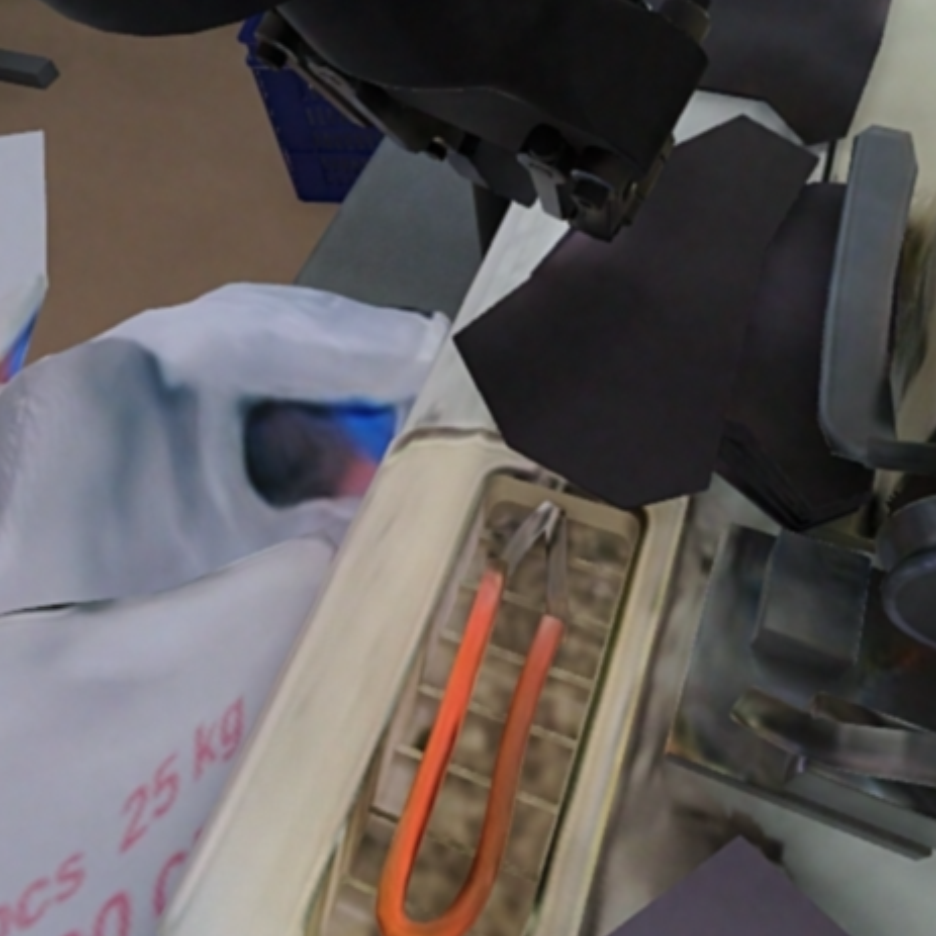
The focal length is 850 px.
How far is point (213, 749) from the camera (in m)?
0.261
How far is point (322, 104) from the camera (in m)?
1.258
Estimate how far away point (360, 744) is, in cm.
22.2
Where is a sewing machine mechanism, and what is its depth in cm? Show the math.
Position in the image: (831, 674)
Edges: (896, 852), (922, 499)
Apparent span = sqrt((922 - 896)^2 + (852 - 499)^2) = 354 px
Physical span ≈ 8.2 cm
Distance from the camera = focal length * physical span / apparent span = 850 * 8.2 / 354 = 19.7 cm
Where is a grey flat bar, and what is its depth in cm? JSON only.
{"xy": [846, 393], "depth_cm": 22.2}
